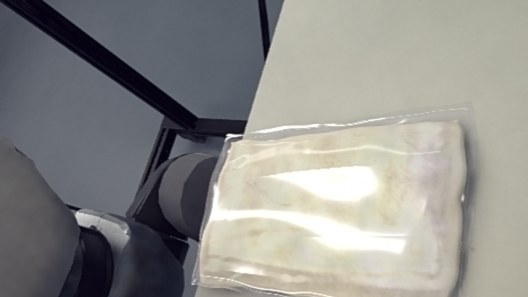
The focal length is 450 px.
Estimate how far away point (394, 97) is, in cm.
24.9
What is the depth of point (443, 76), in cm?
23.7
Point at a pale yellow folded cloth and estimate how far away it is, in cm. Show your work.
Location: (351, 195)
Endpoints: (206, 200), (473, 205)
Span in pixels = √((473 − 206)² + (205 − 200)²) = 267 px
True span ≈ 14.6 cm
Distance from the camera = focal length × true span ÷ span in pixels = 450 × 14.6 ÷ 267 = 24.6 cm
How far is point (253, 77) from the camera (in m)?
1.379
